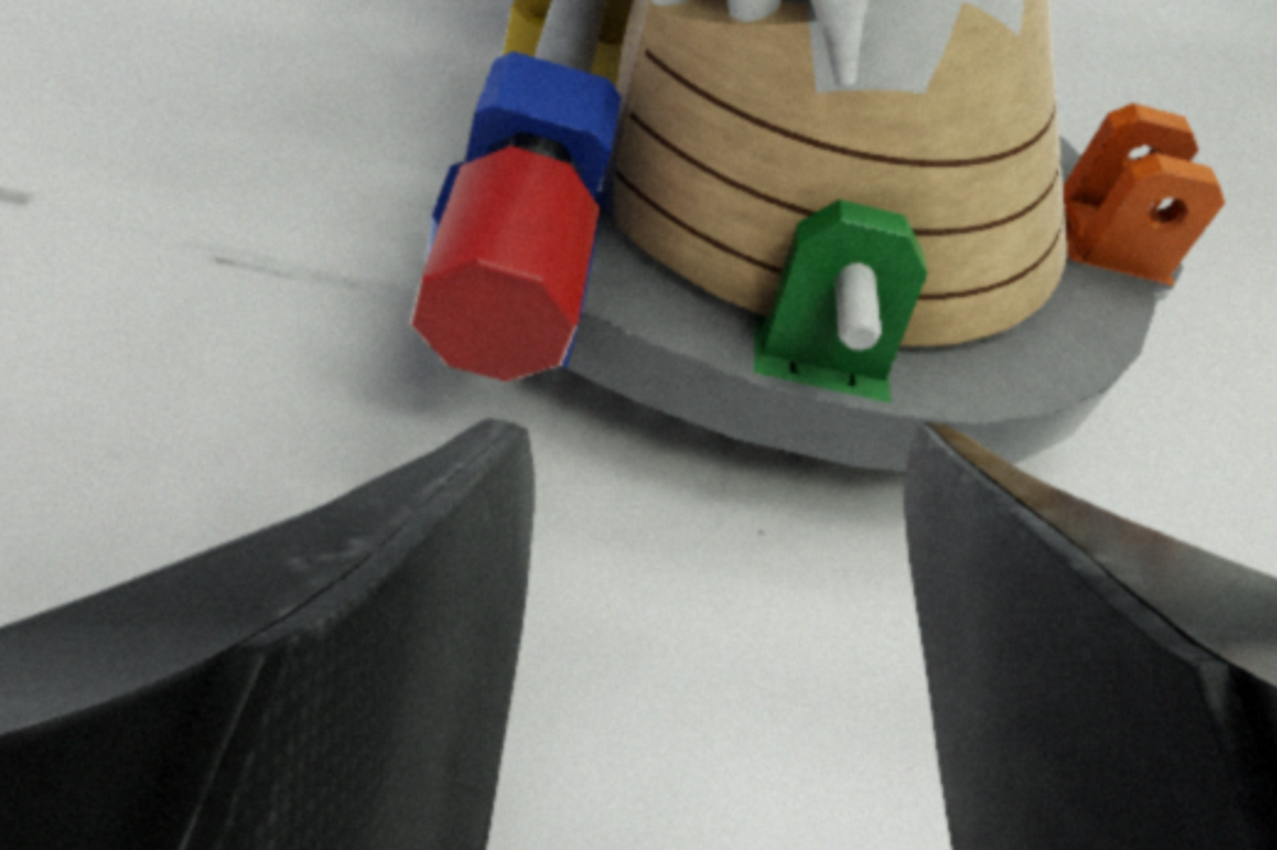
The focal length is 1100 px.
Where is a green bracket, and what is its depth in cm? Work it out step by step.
Pixel: (841, 281)
Opposite edges: (820, 378), (874, 209)
Apparent size = √((874 - 820)² + (378 - 209)²) = 177 px
Actual size ≈ 3.3 cm
Depth = focal length · actual size / apparent size = 1100 · 3.3 / 177 = 20.5 cm
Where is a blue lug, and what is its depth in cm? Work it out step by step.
Pixel: (563, 119)
Opposite edges: (476, 104), (611, 140)
Apparent size = √((611 - 476)² + (140 - 104)²) = 140 px
Actual size ≈ 2.4 cm
Depth = focal length · actual size / apparent size = 1100 · 2.4 / 140 = 18.9 cm
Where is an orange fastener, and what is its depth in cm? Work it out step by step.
Pixel: (1130, 241)
Opposite edges: (1099, 264), (1188, 122)
Apparent size = √((1188 - 1099)² + (264 - 122)²) = 168 px
Actual size ≈ 3.8 cm
Depth = focal length · actual size / apparent size = 1100 · 3.8 / 168 = 24.9 cm
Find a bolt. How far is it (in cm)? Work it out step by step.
Pixel: (534, 259)
Opposite edges: (437, 235), (586, 276)
Apparent size = √((586 - 437)² + (276 - 235)²) = 155 px
Actual size ≈ 2.4 cm
Depth = focal length · actual size / apparent size = 1100 · 2.4 / 155 = 17.0 cm
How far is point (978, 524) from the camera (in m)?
0.087
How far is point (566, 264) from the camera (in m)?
0.167
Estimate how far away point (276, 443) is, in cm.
20.4
